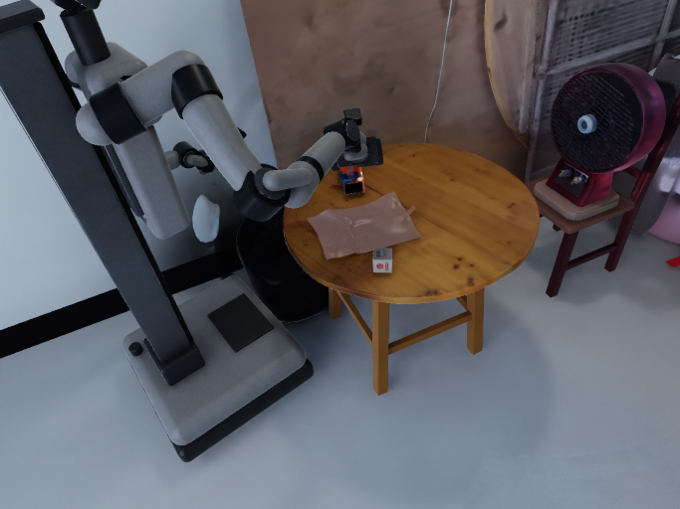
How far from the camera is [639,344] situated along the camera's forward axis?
1.636 meters

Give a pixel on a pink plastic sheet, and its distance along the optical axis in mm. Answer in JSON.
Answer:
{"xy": [387, 211], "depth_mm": 1328}

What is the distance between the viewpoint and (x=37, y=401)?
161.5 centimetres

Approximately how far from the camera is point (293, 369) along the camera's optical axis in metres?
1.478

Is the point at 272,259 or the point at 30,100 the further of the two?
the point at 272,259

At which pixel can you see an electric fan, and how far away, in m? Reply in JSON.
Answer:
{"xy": [611, 129], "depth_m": 1.414}

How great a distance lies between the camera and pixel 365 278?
116.9 centimetres

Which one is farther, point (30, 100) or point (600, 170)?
point (600, 170)

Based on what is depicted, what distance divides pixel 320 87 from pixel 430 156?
1.420 ft

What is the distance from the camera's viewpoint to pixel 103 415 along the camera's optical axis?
1561 mm

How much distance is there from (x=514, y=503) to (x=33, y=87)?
1.467 m

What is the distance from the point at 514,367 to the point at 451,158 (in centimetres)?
69.3

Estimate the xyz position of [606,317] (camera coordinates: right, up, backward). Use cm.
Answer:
(88.2, -21.3, -172.0)

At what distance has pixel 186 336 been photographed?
54.53 inches

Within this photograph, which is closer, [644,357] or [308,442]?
[308,442]

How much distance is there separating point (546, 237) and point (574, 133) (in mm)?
582

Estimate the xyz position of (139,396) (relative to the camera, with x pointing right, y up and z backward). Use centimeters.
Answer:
(-69.9, -49.5, -160.6)

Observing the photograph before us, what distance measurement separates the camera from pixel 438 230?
1274 millimetres

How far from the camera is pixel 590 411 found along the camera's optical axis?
148.3 cm
